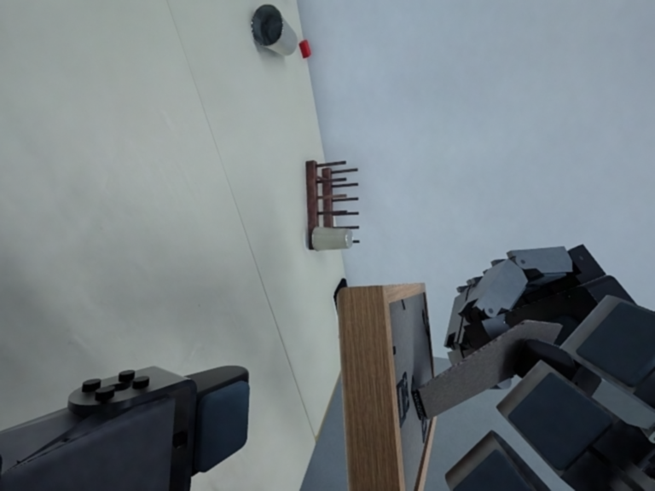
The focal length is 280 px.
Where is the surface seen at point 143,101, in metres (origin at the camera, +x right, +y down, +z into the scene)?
(-0.204, -0.159, 0.309)

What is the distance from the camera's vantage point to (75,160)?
25.1 cm

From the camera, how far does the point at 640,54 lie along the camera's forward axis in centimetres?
50.5

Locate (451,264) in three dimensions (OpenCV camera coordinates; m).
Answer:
(0.362, 0.056, 0.813)

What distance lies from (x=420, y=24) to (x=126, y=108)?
0.599 metres

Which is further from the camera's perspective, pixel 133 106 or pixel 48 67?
pixel 133 106

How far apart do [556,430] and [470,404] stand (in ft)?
3.371

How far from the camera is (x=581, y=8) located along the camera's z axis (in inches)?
19.82

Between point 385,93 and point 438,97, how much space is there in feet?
0.405

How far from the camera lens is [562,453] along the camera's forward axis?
82mm

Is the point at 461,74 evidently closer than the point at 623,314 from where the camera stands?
No

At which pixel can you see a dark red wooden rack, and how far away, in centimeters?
[311, 219], 67.6 centimeters

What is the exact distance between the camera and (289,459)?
0.603m

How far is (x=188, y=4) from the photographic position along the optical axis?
1.195 feet

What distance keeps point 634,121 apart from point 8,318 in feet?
3.140

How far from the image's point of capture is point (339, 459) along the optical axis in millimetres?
967

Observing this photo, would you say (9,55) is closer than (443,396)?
No

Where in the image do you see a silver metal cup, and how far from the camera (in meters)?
[327,239], 0.637 meters

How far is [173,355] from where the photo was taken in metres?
0.343
